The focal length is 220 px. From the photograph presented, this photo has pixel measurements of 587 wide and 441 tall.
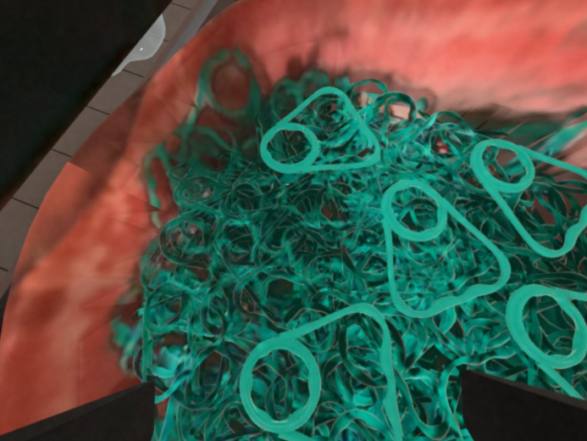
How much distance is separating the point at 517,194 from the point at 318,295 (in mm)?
119

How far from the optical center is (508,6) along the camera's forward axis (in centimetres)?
11.6

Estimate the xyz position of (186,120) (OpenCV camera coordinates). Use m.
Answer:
(-0.078, -0.075, 0.161)

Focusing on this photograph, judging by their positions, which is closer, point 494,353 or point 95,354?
point 494,353

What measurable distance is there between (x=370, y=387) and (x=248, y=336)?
0.075 m

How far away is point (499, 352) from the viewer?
9.9 cm

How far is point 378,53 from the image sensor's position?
0.155m

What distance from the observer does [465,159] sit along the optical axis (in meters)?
0.125

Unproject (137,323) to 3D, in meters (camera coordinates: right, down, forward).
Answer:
(-0.113, 0.074, 0.165)

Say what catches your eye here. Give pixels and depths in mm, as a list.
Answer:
- green carry ring [386,209]: 110 mm
- red container [522,30]: 116 mm

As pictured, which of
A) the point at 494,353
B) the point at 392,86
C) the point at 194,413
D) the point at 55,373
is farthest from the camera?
the point at 392,86

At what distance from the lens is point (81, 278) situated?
146 mm

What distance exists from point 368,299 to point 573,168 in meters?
0.131

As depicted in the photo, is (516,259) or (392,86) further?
(392,86)

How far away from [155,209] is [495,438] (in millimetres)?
212

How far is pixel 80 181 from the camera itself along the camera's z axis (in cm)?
14.0

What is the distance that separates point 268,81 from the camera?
0.154 meters

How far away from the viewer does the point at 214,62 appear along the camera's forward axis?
0.141 meters
